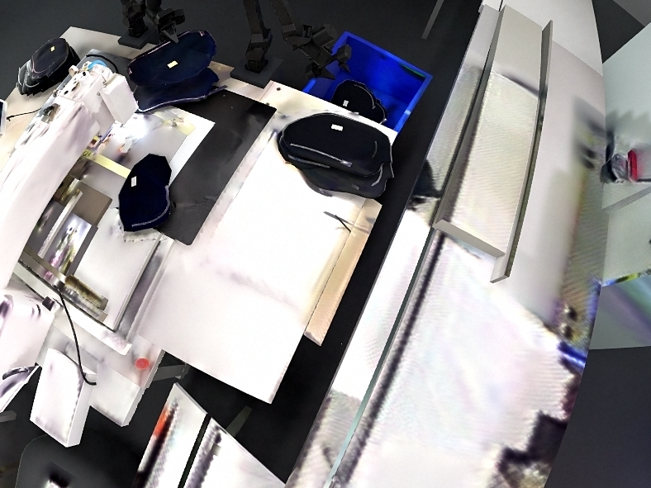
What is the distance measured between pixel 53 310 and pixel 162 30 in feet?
3.084

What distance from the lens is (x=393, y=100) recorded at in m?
1.710

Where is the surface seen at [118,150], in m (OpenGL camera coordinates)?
(-0.681, 0.307, -1.013)

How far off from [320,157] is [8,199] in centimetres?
85.3

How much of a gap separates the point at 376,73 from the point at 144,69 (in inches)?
42.64

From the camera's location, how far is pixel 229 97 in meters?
1.104

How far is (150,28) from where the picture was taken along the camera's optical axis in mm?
1191

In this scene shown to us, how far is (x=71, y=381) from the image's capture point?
767mm

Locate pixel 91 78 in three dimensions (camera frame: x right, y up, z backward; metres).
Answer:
(-0.632, 0.439, -0.744)

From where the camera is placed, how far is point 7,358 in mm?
671

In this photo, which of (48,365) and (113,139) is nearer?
(48,365)

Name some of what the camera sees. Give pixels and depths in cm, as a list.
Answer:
- dark fabric panel [135,201]: 95.3 cm

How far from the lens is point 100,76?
2.478ft

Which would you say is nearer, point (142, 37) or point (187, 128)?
point (187, 128)

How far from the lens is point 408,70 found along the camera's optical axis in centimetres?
147.5

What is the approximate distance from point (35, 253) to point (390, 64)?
5.291ft

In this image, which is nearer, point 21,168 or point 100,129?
point 21,168

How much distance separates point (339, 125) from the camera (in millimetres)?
1027
